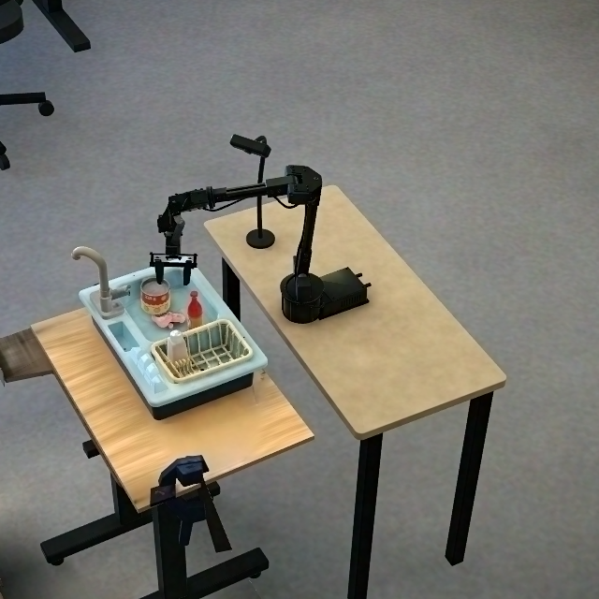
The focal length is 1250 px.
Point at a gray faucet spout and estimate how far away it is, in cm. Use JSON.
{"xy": [96, 258], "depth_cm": 260.2}
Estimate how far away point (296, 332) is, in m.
2.838
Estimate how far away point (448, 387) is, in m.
2.718
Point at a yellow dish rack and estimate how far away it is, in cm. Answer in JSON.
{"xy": [164, 359], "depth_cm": 264.8}
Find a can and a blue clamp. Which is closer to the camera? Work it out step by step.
Can: at (158, 306), depth ≈ 277.2 cm
Blue clamp: at (179, 468), depth ≈ 239.7 cm
Depths: 239.7 < 277.2
Answer: blue clamp
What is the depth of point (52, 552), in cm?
310.9
